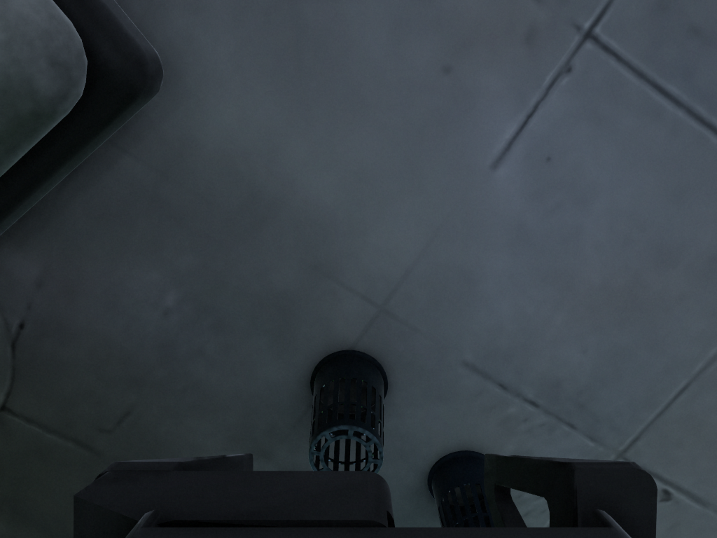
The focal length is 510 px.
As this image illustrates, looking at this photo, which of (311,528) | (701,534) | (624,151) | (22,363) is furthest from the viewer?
(701,534)

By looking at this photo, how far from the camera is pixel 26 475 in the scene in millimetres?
565

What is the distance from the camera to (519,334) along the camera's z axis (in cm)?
50.3

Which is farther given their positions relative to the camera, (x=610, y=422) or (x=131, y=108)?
(x=610, y=422)

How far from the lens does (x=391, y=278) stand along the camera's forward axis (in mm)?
485

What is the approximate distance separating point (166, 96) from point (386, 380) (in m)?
0.33

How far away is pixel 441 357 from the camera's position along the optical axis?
512 mm

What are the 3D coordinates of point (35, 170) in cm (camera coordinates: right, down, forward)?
(-22.0, -6.7, 34.6)

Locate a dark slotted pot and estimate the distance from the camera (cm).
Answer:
[349, 426], 41.0 cm

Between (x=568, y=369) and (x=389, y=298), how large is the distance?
0.20 meters

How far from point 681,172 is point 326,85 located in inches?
12.60

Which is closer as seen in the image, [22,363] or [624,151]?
[624,151]

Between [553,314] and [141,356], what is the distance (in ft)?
1.35

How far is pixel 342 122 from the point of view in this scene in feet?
1.43

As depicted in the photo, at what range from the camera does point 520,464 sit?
157 millimetres

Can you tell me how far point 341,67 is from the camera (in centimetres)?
42.3

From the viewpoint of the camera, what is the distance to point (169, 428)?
543 mm

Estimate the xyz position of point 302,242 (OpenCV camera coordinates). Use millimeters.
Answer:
(-52, -24, 473)
